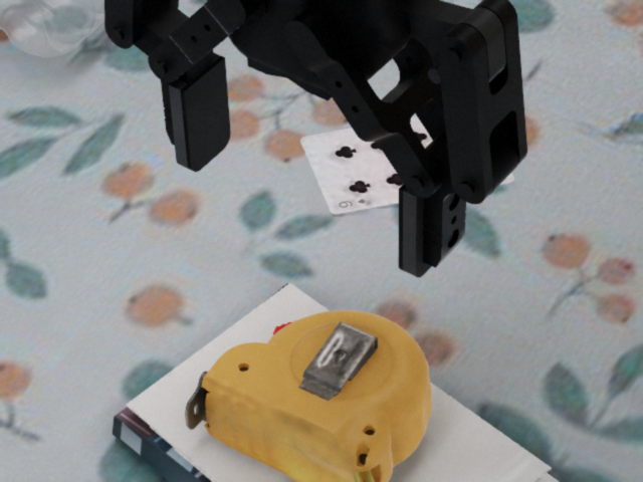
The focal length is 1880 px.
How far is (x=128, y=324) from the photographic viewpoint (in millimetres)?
790

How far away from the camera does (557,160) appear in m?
0.85

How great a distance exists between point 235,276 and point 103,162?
10.0cm

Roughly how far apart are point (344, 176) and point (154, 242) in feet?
0.30

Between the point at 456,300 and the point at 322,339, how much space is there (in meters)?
0.11

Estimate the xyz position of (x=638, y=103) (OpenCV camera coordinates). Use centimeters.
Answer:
(14.8, -6.4, 87.8)

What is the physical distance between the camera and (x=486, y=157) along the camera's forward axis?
55.2 cm

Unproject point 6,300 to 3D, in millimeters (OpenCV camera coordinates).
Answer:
(-134, 26, 803)

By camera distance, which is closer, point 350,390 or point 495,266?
point 350,390

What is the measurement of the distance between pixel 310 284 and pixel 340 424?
0.457 ft

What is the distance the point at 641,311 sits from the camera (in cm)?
78.5

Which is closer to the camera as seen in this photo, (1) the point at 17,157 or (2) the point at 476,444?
(2) the point at 476,444

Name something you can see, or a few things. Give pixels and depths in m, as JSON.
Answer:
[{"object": "yellow tape measure", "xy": [358, 424], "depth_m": 0.675}]

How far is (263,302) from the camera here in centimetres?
77.0

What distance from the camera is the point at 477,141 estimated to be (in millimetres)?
546

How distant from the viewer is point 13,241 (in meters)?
0.83

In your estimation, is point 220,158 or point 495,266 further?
point 220,158

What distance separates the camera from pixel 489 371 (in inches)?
30.09
